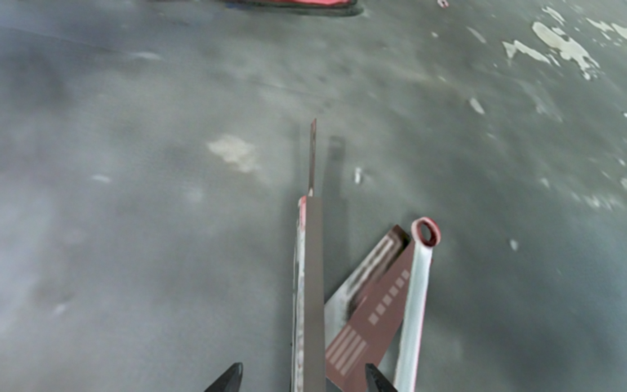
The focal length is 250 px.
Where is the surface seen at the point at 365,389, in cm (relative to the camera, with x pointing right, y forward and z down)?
(3.0, 14.5, 11.3)

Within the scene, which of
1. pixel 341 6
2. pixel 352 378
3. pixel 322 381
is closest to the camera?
pixel 322 381

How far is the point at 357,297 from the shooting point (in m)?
0.165

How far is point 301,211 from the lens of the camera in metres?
0.150

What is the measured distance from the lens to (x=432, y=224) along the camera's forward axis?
198mm

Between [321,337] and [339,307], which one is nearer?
[321,337]

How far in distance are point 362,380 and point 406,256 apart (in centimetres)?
8.6

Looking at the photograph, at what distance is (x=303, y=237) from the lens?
14.4 cm

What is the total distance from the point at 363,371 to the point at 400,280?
0.206 ft

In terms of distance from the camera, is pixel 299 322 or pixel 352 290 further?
pixel 352 290

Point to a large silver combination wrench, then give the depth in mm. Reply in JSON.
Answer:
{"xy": [405, 361], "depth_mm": 154}

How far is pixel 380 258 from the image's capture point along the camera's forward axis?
7.12 inches

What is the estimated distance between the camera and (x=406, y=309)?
0.549ft

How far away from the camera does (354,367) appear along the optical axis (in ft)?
0.485

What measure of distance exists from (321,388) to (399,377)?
6.3 centimetres

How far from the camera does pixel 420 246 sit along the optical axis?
0.616 feet

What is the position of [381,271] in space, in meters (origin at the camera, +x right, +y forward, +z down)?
(0.049, 0.177, 0.054)
